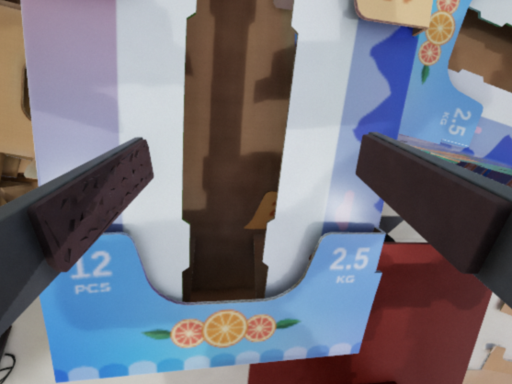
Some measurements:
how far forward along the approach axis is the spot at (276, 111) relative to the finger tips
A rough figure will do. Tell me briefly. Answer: 15 centimetres in the pointing direction.
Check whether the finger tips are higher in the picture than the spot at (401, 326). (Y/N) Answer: Y.
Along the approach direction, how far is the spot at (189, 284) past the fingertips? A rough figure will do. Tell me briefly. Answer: Estimated 6 centimetres.
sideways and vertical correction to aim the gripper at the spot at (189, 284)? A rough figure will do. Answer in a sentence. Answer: Slide 6 centimetres left and 16 centimetres down.
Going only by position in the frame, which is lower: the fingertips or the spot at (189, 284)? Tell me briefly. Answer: In the frame, the spot at (189, 284) appears lower than the fingertips.
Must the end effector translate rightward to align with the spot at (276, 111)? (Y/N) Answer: Y
